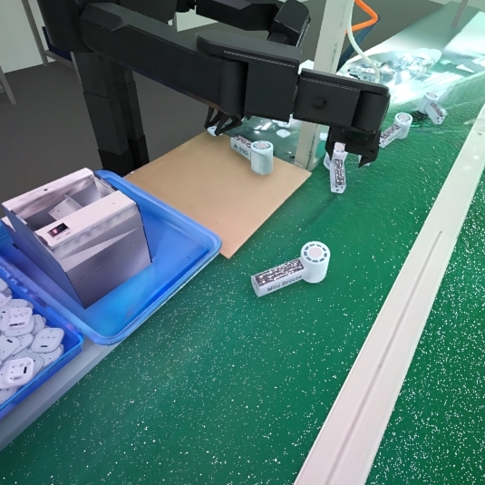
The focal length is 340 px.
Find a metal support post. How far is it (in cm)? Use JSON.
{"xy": [329, 51], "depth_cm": 66.8}
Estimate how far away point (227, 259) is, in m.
0.652
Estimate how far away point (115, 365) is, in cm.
48.6
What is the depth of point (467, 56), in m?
1.927
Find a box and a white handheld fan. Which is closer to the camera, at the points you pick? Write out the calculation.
Box: at (92, 238), depth: about 45.7 cm
White handheld fan: at (400, 119), depth: about 106.4 cm
Compare the depths: 45.7 < 106.4
Closer: box
